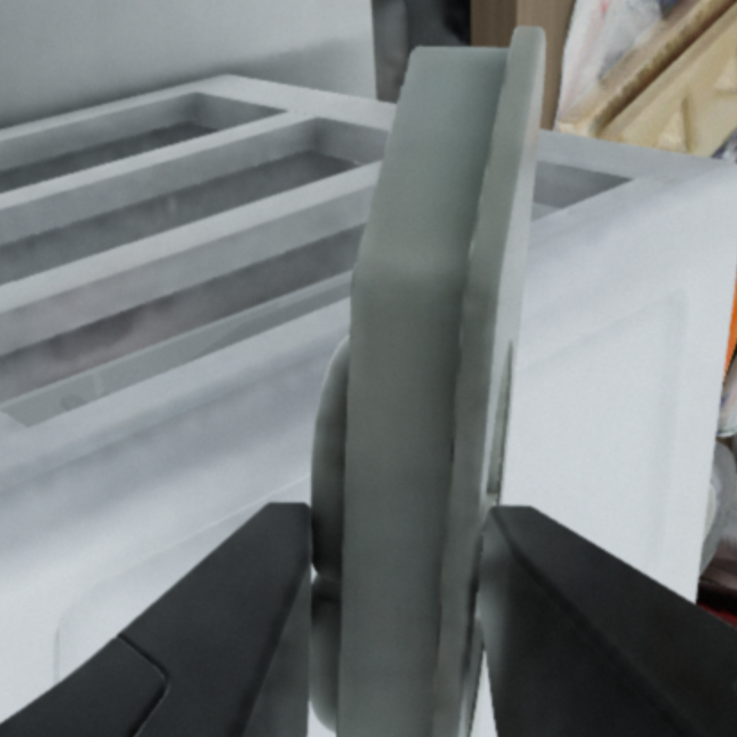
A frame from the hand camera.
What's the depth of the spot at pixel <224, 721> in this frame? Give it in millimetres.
63 millimetres
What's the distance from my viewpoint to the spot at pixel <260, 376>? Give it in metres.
0.174 metres
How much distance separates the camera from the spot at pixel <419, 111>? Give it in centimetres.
10.1 centimetres
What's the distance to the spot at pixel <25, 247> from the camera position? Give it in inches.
10.4 inches
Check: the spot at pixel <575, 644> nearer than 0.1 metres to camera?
Yes
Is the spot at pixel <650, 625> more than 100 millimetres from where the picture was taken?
No
